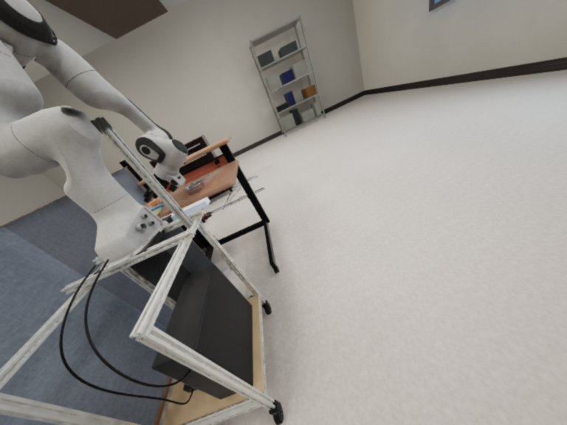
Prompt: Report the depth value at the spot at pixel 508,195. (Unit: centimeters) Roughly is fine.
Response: Approximately 92 cm

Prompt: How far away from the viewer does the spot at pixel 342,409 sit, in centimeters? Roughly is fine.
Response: Approximately 57 cm

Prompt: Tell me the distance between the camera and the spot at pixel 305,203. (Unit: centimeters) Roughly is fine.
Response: Approximately 161 cm

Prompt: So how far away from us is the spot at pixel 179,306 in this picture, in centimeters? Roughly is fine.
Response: Approximately 55 cm

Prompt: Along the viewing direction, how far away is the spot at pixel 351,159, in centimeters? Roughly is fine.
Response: Approximately 196 cm

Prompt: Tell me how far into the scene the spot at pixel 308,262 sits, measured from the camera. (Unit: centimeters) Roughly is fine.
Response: Approximately 107 cm

